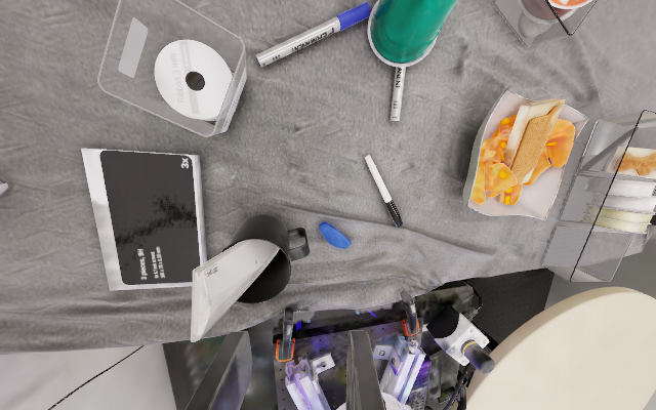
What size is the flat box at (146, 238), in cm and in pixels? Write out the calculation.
Actual size ≈ 19.1 cm
Edge pixels: (140, 151), (150, 287)
Apparent size = √((150 − 140)² + (287 − 151)²) = 136 px
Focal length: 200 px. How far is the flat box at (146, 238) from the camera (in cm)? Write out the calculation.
Depth = focal length × actual size / apparent size = 200 × 19.1 / 136 = 28.1 cm
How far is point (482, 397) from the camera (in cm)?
56.5
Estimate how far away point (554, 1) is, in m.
0.277
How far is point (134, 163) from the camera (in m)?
0.255
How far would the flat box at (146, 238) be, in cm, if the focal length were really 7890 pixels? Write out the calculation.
Depth = focal length × actual size / apparent size = 7890 × 19.1 / 136 = 1108.1 cm
